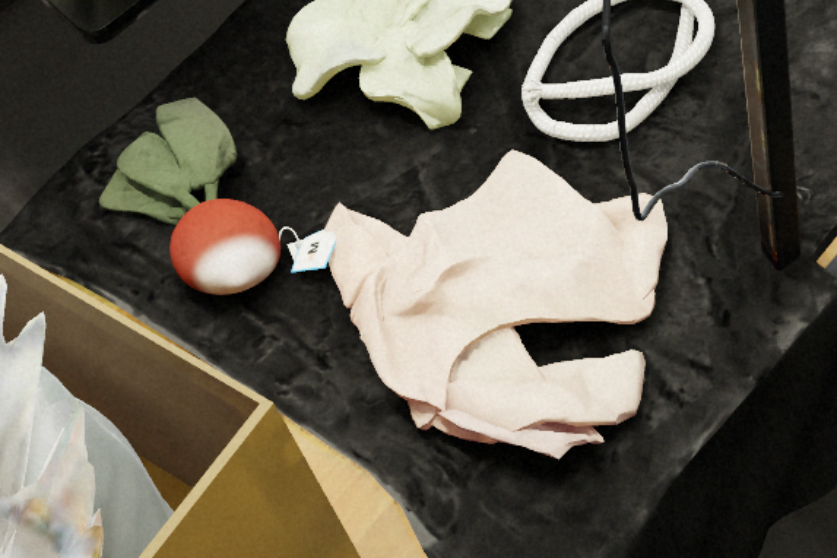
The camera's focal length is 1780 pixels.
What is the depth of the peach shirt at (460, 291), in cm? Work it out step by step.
Physical span: about 25.0 cm
Opposite edges: (331, 270), (637, 321)
Apparent span = sqrt((637 - 331)^2 + (321 - 270)^2) = 310 px
Distance from the camera = focal length * physical span / apparent span = 1780 * 25.0 / 310 = 143.5 cm
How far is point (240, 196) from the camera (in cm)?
150.0
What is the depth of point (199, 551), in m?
1.02
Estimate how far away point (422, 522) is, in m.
1.30
